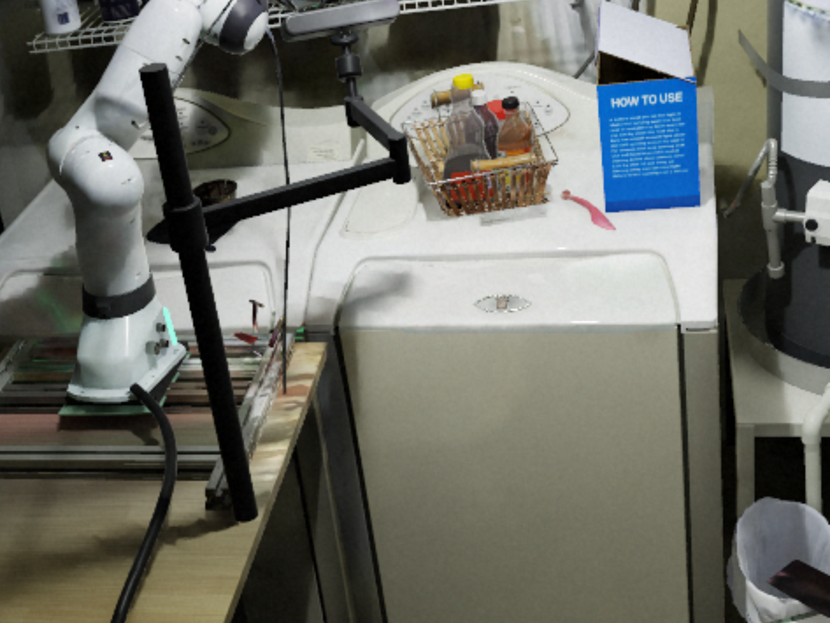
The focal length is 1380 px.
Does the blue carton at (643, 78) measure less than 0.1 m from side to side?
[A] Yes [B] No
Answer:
B
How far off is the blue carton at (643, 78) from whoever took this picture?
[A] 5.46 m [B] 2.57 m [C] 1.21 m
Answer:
B
